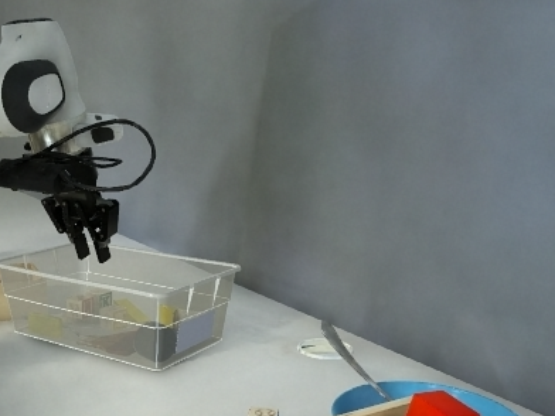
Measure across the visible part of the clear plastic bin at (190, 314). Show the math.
Physical span ~ 33.1 cm
Opposite edges: (3, 287), (225, 321)
Span in pixels = sqrt((225 - 3)**2 + (321 - 287)**2) = 225 px
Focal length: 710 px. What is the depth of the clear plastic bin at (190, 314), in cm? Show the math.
Depth = focal length * physical span / span in pixels = 710 * 33.1 / 225 = 104.4 cm
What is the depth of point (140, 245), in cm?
172.1
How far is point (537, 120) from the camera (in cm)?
78.7
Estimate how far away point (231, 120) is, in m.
1.326
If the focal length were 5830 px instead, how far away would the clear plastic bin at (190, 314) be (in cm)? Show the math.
Depth = focal length * physical span / span in pixels = 5830 * 33.1 / 225 = 857.7 cm
